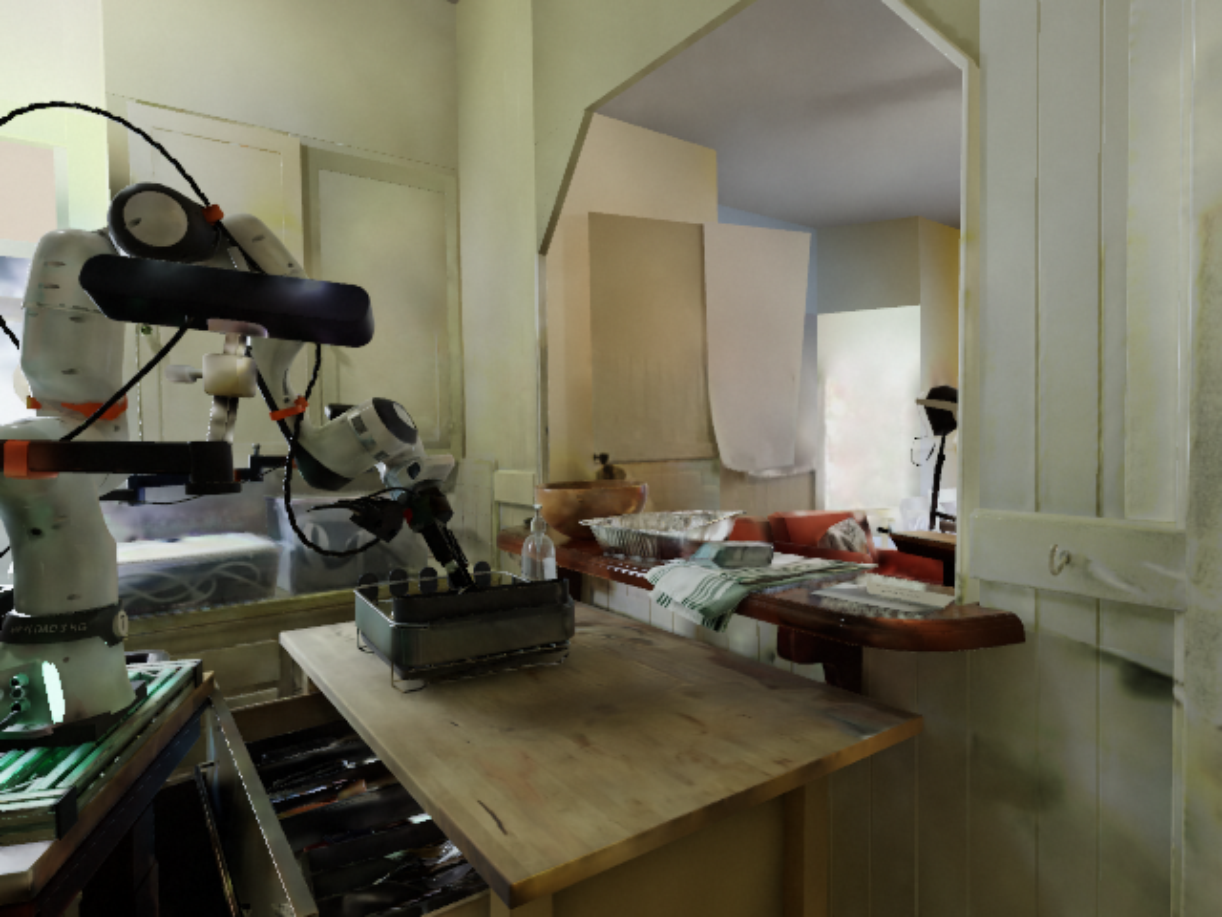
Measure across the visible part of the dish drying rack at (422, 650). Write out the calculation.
True span: about 40.1 cm
Edge pixels: (357, 633), (574, 620)
Apparent span = sqrt((574 - 357)^2 + (633 - 620)^2) = 217 px
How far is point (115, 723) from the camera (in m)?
0.940
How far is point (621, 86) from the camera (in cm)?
165.1
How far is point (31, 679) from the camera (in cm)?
87.9
